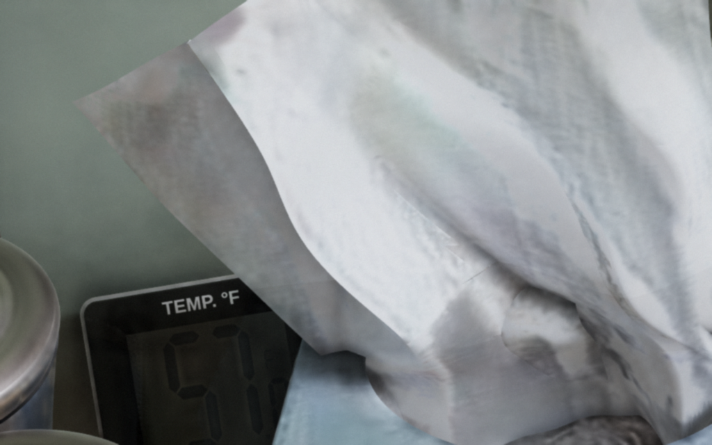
Input: What's the distance from my viewpoint to point (x=673, y=67) in centimeters?
Output: Roughly 56.6 cm.
Input: Estimate the camera's range to point (x=659, y=61). Answer in centimeters.
Output: Roughly 56.4 cm.
Input: Which is at a greater distance from the camera, point (x=17, y=49) or point (x=180, y=147)?
Output: Point (x=17, y=49).
Input: From the camera's point of view, which is nearer: point (x=109, y=415) or point (x=469, y=382)?
Output: Point (x=469, y=382).
Input: Give me the direct distance from point (x=673, y=67) to point (x=17, y=49). Answer in centimeters.
Output: Roughly 19.2 cm.
Input: What is the distance between point (x=109, y=415) and point (x=659, y=61), measured point to point in centimeters?
Output: Roughly 22.1 cm.
Input: What's the depth to point (x=655, y=339) in centimeters?
Output: Roughly 60.0 cm.
Input: What's the distance between point (x=469, y=382) and point (x=655, y=339) in centimeters?
Output: Roughly 4.5 cm.
